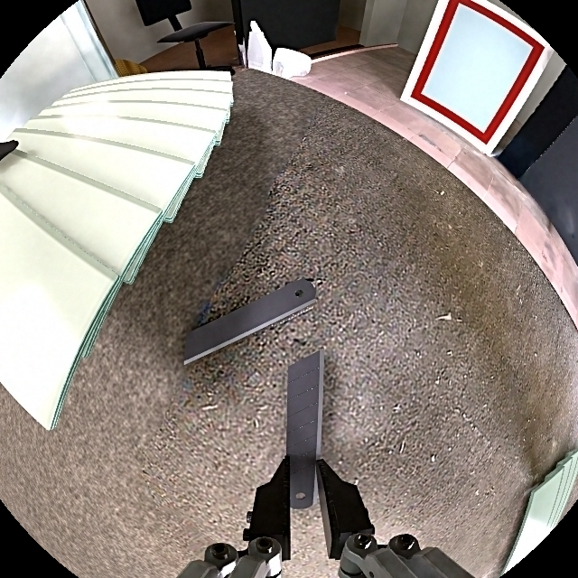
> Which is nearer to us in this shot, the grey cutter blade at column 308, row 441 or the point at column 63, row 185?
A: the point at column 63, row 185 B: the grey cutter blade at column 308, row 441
A
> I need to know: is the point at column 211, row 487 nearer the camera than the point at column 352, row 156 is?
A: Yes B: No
A
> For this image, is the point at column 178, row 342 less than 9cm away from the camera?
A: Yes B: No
B
